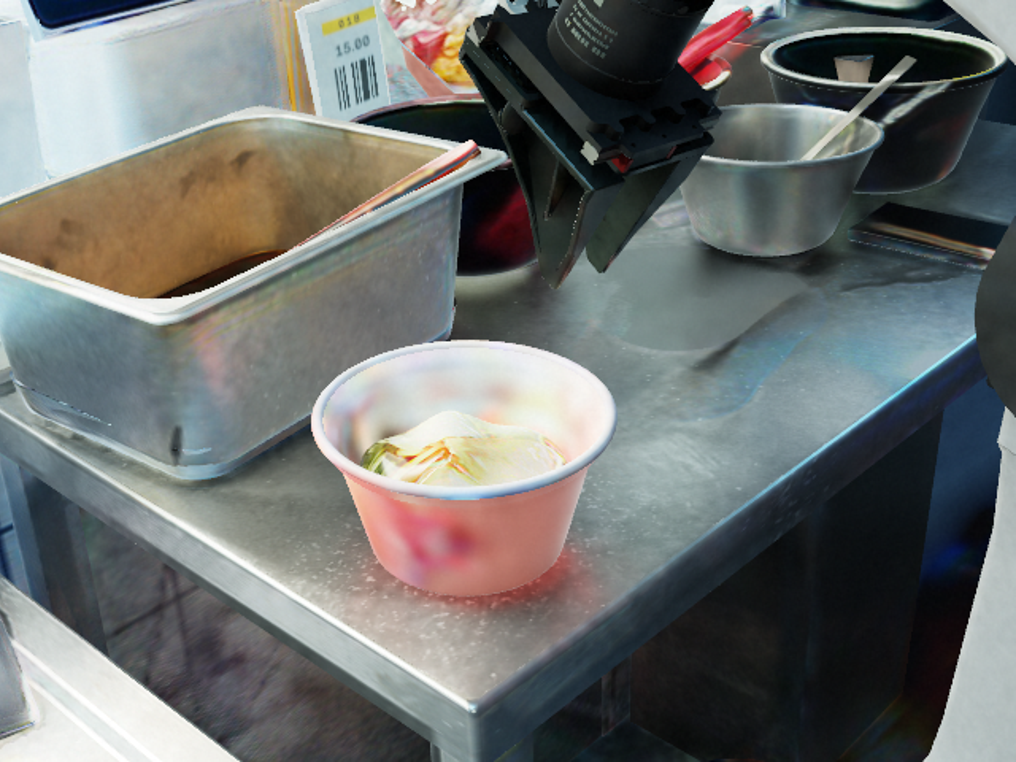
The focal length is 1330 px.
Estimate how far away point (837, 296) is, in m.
1.033
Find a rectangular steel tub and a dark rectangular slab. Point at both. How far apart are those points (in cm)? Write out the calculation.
Rectangular steel tub: pixel (92, 313), depth ≈ 80.9 cm
Dark rectangular slab: pixel (902, 237), depth ≈ 108.9 cm
Gap in the image plane ≈ 60.0 cm
Depth gap = 108.9 − 80.9 = 28.0 cm
Straight-line distance = √(gap in the image plane² + depth gap²) = √(60.0² + 28.0²) = 66.2 cm
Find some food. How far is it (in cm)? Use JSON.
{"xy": [456, 427], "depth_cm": 75.7}
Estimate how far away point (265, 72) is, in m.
1.255
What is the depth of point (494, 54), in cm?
60.4
